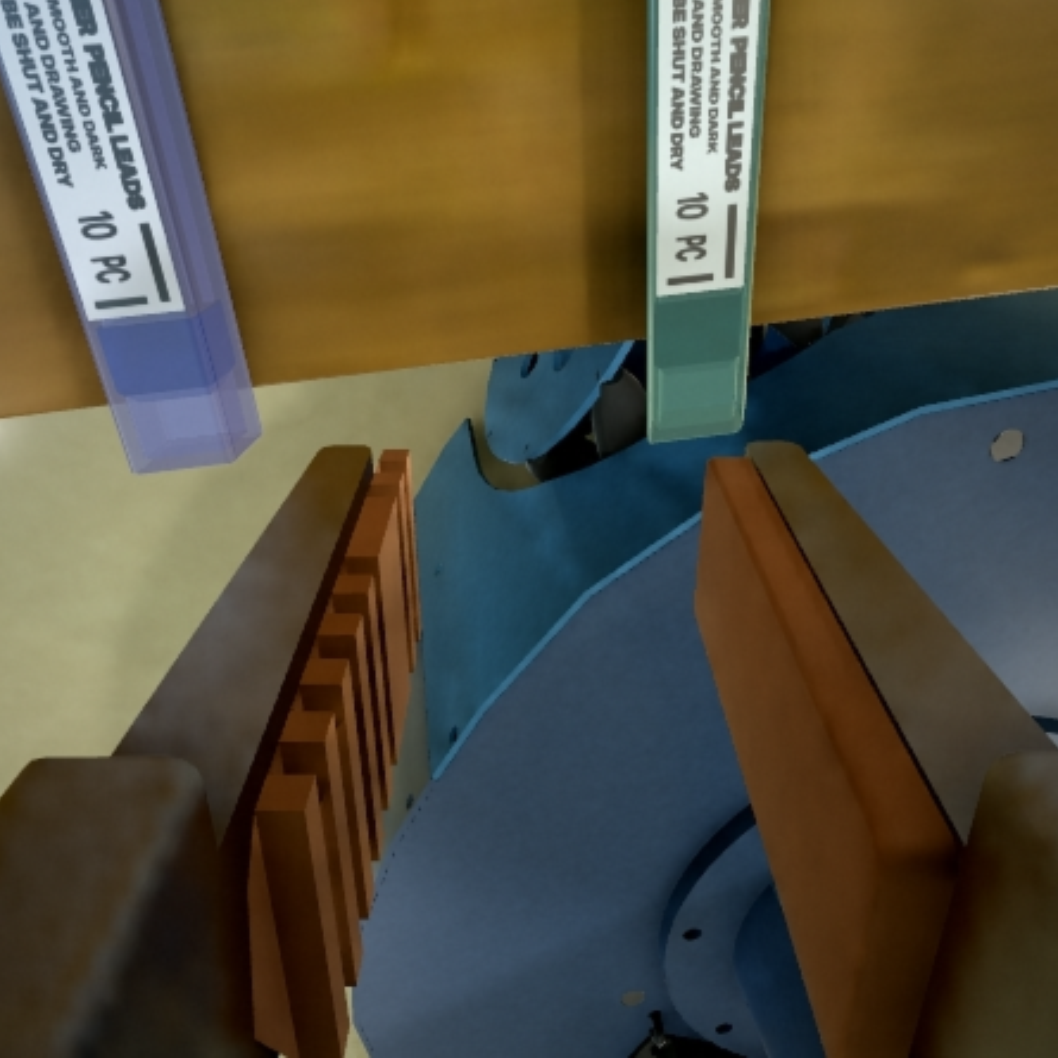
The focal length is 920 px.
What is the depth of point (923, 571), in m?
0.342
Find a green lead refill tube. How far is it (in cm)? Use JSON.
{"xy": [716, 60], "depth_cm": 6.7}
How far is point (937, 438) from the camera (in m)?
0.312
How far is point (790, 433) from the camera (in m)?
0.322
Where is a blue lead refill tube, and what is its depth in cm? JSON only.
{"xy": [179, 341], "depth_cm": 7.3}
